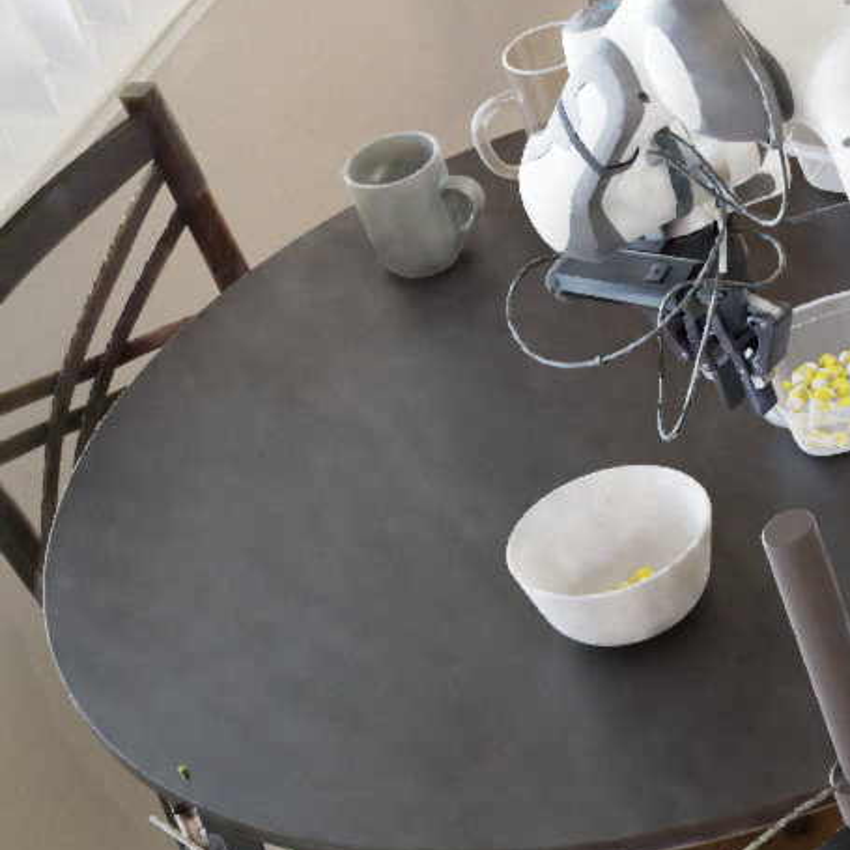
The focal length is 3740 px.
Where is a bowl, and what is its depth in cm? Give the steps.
Position in the image: (606, 524)
Edge pixels: (530, 599), (711, 509)
Size in pixels = sqrt((711 - 530)^2 + (599 - 509)^2) = 202 px
Real size ≈ 15.3 cm
Distance = focal length * real size / size in pixels = 3740 * 15.3 / 202 = 283.3 cm
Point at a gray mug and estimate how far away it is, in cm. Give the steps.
Position in the image: (408, 223)
Edge pixels: (387, 136), (451, 264)
Size in pixels = sqrt((451 - 387)^2 + (264 - 136)^2) = 143 px
Real size ≈ 12.9 cm
Distance = focal length * real size / size in pixels = 3740 * 12.9 / 143 = 337.4 cm
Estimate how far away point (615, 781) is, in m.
2.724
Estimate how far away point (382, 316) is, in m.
3.321
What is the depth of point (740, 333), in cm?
282.8
